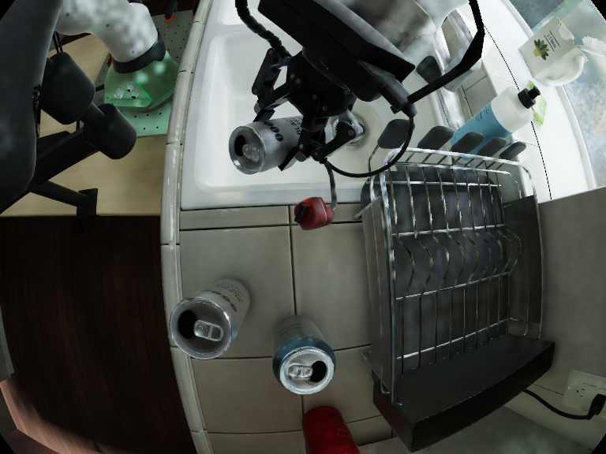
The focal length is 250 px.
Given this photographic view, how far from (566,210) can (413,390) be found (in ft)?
1.167

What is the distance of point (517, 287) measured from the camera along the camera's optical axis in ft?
1.080

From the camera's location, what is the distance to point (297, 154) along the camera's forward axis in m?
0.270

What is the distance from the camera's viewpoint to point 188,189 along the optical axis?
13.41 inches

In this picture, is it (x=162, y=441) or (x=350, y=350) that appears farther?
(x=162, y=441)

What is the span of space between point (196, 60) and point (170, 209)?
0.287 metres

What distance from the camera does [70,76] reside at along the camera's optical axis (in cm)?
7.3

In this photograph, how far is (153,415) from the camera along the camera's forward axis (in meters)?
1.036

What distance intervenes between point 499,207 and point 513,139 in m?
0.135

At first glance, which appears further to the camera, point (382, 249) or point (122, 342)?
point (122, 342)

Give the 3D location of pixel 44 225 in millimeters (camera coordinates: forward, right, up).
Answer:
(1064, -1740, 8)

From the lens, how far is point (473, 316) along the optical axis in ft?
1.173

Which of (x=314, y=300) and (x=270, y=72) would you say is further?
(x=314, y=300)

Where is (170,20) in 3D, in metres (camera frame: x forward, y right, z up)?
(0.549, -0.434, 0.674)

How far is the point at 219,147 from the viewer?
0.459m

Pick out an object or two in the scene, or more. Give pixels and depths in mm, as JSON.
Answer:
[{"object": "silver can", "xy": [250, 140], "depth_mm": 250}, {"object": "grey metal dish rack", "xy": [521, 269], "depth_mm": 322}, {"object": "dish rack cutlery holder", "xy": [514, 367], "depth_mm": 217}]

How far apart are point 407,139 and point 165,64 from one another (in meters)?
0.549

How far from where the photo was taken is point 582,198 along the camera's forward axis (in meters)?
0.205
